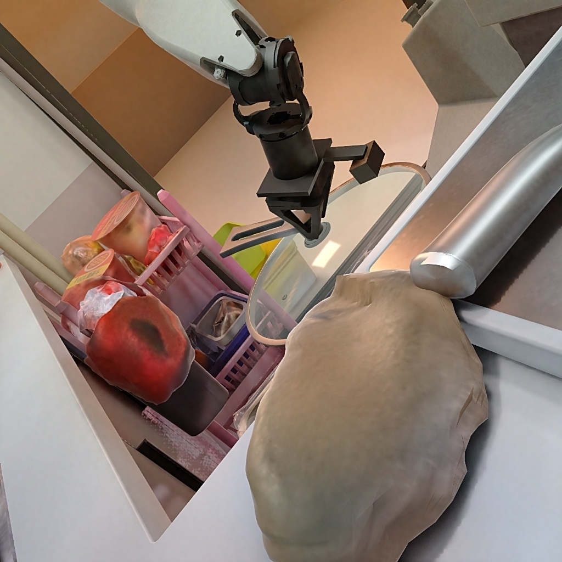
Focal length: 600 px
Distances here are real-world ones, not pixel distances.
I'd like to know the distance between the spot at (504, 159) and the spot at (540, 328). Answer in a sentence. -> As the crow flies, the spot at (504, 159) to the spot at (540, 328) is 12.1 cm.
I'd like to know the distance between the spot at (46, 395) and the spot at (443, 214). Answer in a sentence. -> As the crow flies, the spot at (46, 395) to the spot at (443, 214) is 41.9 cm.
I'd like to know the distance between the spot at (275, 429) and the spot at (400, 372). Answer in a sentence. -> As the crow flies, the spot at (275, 429) to the spot at (400, 372) is 5.7 cm.
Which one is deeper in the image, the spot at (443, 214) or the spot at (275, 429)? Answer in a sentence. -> Comparing how far the spot at (275, 429) and the spot at (443, 214) are from the camera, the farther is the spot at (443, 214).
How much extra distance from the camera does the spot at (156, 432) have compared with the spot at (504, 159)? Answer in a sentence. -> Seen from the camera, the spot at (156, 432) lies further off than the spot at (504, 159) by about 63.5 cm.
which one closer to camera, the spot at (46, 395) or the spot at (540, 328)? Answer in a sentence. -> Out of the spot at (46, 395) and the spot at (540, 328), closest to the camera is the spot at (540, 328).
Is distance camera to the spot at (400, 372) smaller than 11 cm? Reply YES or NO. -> NO
